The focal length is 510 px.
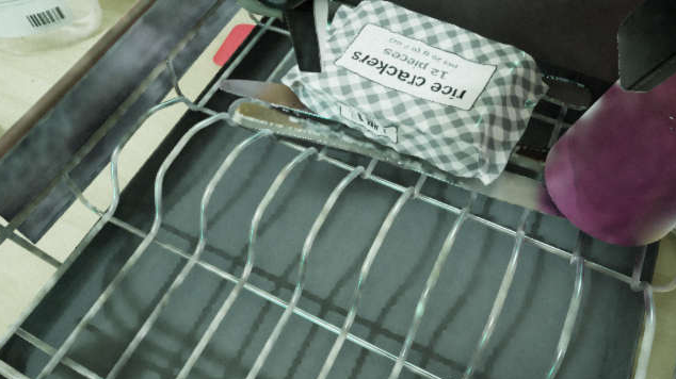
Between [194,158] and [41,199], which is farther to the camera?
[194,158]

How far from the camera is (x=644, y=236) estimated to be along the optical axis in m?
0.261

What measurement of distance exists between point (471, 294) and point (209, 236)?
164 mm

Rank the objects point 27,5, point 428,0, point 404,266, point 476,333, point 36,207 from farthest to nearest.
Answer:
1. point 27,5
2. point 428,0
3. point 404,266
4. point 476,333
5. point 36,207

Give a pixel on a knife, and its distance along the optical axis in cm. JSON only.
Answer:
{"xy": [285, 121], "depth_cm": 31.8}

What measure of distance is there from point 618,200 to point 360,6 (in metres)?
0.187

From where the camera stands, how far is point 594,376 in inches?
10.68

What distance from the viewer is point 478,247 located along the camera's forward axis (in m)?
0.311

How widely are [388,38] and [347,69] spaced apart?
0.115 feet

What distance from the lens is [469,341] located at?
285 millimetres

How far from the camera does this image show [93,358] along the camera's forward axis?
293 mm

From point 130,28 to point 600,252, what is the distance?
0.297 m

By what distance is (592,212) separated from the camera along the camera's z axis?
0.853ft

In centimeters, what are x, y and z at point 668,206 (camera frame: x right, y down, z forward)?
(15.3, 0.8, 23.7)

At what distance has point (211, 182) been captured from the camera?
0.877 ft

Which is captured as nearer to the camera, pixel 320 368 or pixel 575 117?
pixel 320 368

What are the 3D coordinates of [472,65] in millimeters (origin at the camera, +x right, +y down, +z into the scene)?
(76, -71, 289)

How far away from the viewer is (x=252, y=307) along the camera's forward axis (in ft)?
0.991
